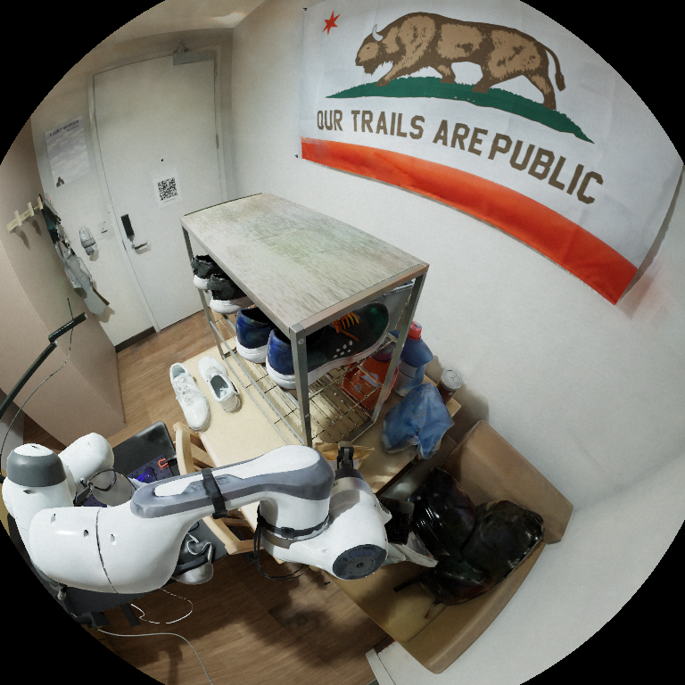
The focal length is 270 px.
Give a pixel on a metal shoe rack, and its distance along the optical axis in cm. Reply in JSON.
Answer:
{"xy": [351, 267], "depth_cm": 43.2}

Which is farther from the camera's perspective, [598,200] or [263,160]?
[263,160]

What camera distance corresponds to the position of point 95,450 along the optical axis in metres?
0.380

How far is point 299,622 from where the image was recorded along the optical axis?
2.680ft

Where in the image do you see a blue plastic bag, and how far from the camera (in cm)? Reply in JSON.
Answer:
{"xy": [404, 425], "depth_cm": 81.5}

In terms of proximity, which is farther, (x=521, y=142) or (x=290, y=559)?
(x=521, y=142)

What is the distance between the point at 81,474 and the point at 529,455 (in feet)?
4.591

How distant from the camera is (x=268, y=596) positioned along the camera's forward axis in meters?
0.909

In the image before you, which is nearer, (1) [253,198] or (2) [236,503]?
(2) [236,503]

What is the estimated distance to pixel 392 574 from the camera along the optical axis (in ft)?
2.449

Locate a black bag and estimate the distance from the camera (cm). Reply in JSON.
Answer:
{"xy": [439, 499], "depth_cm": 74.2}

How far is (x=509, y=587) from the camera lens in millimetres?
505

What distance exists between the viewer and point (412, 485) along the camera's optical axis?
2.721 feet

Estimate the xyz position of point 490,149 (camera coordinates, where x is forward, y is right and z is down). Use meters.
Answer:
(0.484, 0.381, -0.499)

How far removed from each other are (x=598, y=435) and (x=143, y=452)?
159.0 centimetres

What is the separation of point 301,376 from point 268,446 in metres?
0.572

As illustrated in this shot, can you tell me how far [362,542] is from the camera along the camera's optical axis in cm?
25.0

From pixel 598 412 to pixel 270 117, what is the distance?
2.013 m

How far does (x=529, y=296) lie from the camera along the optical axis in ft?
2.009

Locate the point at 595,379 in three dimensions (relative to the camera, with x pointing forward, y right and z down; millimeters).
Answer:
(506, 718, 105)
